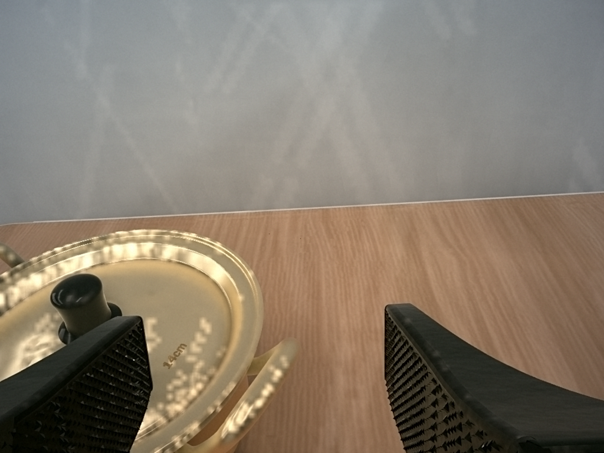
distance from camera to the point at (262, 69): 382 millimetres
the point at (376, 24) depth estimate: 362 millimetres
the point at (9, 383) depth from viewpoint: 83 millimetres
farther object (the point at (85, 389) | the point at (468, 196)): the point at (468, 196)
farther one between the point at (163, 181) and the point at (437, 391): the point at (163, 181)
